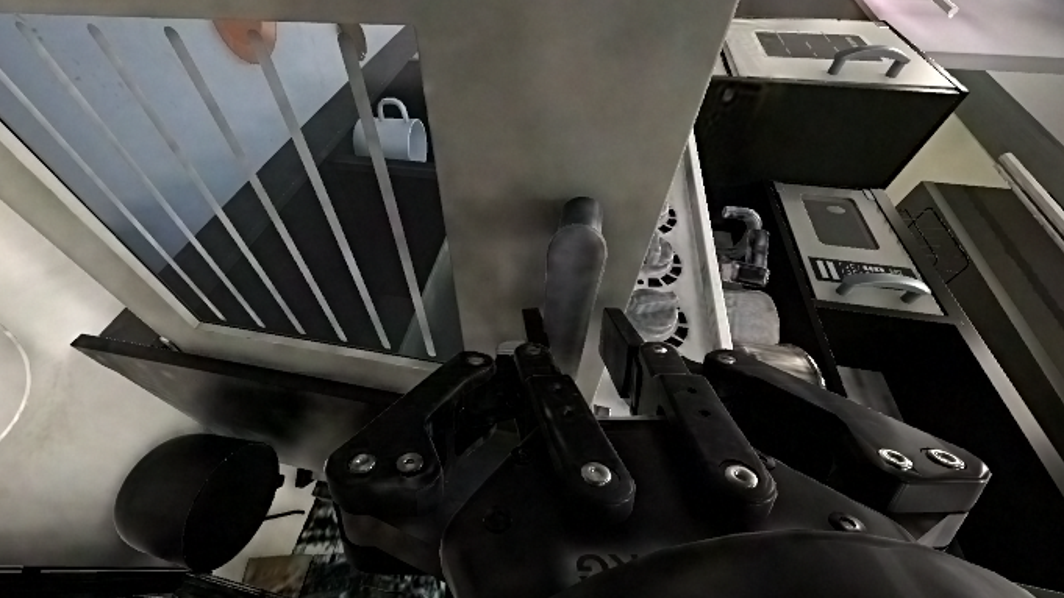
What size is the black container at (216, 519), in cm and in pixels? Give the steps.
Physical size: about 14.6 cm
Opposite edges: (138, 462), (259, 527)
Apparent size = sqrt((259 - 138)^2 + (527 - 462)^2) = 137 px
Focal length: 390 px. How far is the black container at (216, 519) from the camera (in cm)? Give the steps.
Depth = focal length * physical size / apparent size = 390 * 14.6 / 137 = 41.6 cm
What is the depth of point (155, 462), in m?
0.38
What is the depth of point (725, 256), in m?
0.65
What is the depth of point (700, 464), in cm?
7.4
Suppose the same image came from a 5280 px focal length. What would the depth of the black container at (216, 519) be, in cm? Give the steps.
Depth = focal length * physical size / apparent size = 5280 * 14.6 / 137 = 562.7 cm
